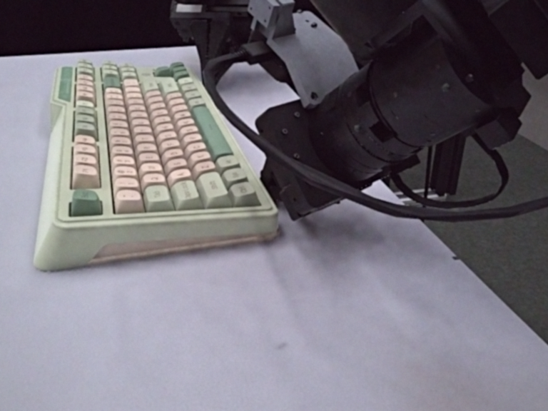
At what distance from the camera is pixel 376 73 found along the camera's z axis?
0.993ft

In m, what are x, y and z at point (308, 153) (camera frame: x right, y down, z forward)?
(0.020, -0.031, 0.344)

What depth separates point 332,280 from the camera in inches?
13.86

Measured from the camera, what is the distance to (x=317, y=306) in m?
0.330

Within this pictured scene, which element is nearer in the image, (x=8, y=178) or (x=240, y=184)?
(x=240, y=184)

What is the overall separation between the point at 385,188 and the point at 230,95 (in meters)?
0.270

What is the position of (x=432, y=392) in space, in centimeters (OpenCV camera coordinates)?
(7.4, 8.7, 27.4)

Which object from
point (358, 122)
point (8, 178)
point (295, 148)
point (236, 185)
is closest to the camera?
point (358, 122)

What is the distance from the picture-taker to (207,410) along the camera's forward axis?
262mm

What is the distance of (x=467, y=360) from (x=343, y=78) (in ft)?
0.595

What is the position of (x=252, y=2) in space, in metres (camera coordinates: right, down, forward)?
(-0.013, -0.122, 0.348)

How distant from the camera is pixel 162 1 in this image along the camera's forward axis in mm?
1632

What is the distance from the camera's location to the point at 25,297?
13.08 inches

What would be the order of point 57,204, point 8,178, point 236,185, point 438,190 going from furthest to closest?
point 438,190 > point 8,178 > point 236,185 > point 57,204

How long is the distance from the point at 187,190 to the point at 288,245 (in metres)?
0.077

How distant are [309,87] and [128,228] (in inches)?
5.53

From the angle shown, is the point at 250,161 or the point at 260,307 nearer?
the point at 260,307

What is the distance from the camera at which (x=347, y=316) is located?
1.056 ft

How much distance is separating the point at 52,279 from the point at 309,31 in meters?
0.224

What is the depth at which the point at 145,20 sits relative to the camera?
1647 mm

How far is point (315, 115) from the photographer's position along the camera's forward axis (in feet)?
1.138

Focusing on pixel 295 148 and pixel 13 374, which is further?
pixel 295 148

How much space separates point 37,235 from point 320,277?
19.2 cm
